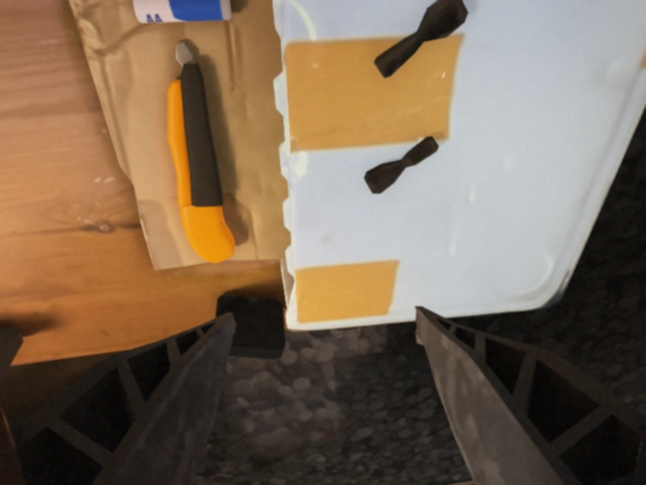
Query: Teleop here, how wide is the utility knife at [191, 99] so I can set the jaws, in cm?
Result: around 2.8 centimeters
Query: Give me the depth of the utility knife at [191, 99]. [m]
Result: around 0.261 meters
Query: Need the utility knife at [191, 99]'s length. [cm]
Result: around 13.1 centimeters
